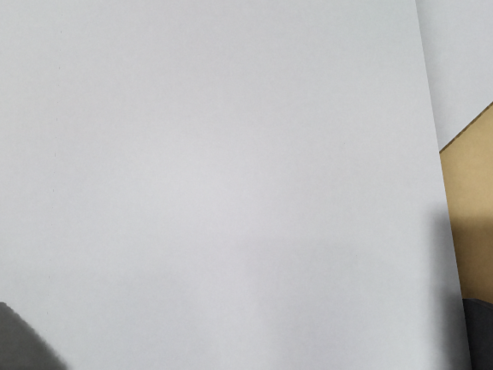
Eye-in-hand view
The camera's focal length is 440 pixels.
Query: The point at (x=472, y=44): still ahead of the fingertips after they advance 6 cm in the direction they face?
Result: No.
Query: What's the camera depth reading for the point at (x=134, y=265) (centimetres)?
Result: 9.6 cm or so.
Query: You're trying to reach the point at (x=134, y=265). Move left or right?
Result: Confirmed: left.
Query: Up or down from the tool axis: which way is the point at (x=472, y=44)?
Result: Move up.
